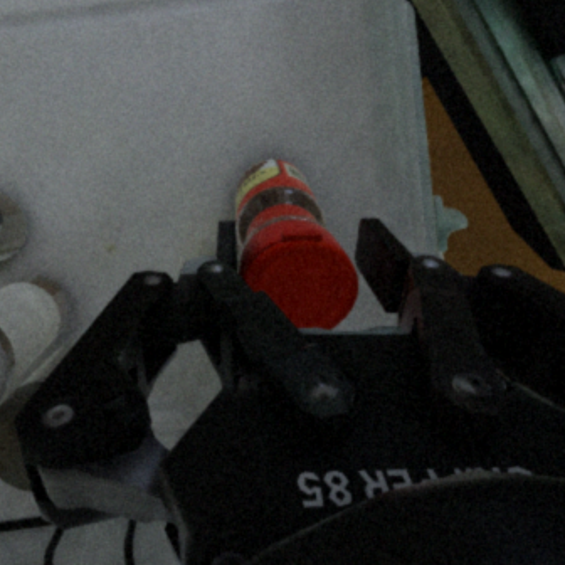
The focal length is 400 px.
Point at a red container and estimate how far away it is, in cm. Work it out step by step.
Location: (286, 194)
Edge pixels: (235, 211), (312, 194)
Apparent span = √((312 − 235)² + (211 − 194)²) = 79 px
True span ≈ 3.9 cm
Distance from the camera = focal length × true span ÷ apparent span = 400 × 3.9 ÷ 79 = 19.7 cm
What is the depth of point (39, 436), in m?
0.070
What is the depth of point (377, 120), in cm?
25.4
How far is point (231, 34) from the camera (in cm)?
24.5
